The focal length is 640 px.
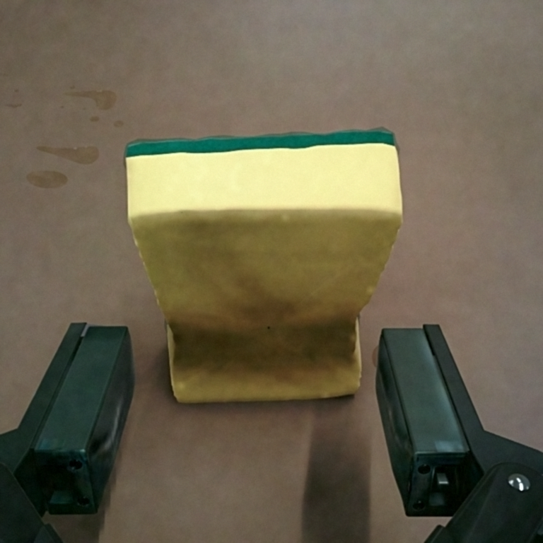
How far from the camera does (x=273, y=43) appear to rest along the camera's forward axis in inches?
14.99

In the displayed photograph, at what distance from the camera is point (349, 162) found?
6.21 inches

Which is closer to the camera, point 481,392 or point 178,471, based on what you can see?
point 178,471

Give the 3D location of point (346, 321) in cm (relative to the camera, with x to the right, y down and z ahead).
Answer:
(2.2, 1.5, 19.0)

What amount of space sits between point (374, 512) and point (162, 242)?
11.7 cm

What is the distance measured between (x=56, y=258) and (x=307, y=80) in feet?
0.581

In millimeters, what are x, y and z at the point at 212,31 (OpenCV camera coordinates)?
(-35, -144, 384)

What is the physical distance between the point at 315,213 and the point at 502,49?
308mm

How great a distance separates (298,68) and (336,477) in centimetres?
23.9

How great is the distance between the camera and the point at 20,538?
0.105m

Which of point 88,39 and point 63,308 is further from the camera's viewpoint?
point 88,39

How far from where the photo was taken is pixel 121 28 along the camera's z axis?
0.377 m

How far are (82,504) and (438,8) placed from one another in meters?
0.395

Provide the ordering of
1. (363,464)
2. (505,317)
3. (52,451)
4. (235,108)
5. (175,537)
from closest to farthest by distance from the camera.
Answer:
(52,451)
(175,537)
(363,464)
(505,317)
(235,108)

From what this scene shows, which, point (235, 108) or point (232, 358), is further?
point (235, 108)

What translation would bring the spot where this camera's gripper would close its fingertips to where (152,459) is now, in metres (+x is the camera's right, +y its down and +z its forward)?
(-0.035, 0.045, 0.027)

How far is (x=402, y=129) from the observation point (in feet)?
1.109

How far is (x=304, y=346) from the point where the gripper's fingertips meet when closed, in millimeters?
21

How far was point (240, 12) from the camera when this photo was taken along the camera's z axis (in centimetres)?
40.0

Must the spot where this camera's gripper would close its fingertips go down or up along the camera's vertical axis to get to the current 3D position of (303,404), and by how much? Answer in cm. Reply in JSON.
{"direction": "down", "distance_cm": 3.0}

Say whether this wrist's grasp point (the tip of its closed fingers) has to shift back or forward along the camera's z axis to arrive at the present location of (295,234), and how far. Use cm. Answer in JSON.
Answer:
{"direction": "back", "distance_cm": 3.0}

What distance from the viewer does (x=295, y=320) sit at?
18.8 centimetres

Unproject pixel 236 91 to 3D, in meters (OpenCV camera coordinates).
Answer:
(-0.019, -0.098, 0.347)

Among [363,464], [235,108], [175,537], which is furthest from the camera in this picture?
[235,108]

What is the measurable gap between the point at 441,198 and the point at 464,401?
0.178m

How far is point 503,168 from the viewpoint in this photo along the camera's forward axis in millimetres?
324

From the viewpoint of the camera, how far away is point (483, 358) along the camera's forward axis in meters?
0.249
